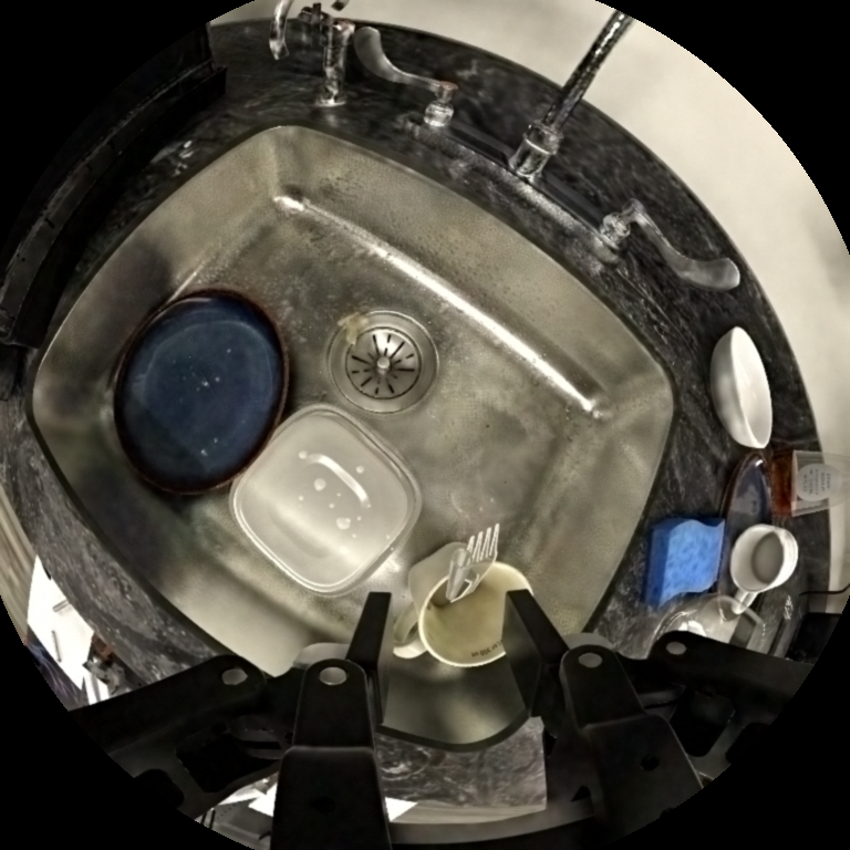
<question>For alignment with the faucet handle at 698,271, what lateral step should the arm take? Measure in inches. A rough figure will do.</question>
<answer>Right: 9 in</answer>
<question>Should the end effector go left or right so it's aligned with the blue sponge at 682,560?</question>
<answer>Right</answer>
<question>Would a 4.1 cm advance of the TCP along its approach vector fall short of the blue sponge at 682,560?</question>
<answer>Yep</answer>
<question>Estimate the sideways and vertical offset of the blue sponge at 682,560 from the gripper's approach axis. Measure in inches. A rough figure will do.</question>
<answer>Right: 8 in, then down: 2 in</answer>
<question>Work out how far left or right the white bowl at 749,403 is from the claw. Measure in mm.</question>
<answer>Right: 408 mm</answer>
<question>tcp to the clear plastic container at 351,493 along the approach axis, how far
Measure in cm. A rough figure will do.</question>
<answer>17 cm</answer>
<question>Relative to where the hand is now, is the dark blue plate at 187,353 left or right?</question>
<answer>Left</answer>
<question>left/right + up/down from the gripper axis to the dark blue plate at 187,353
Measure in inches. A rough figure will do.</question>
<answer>Left: 10 in, then up: 6 in</answer>
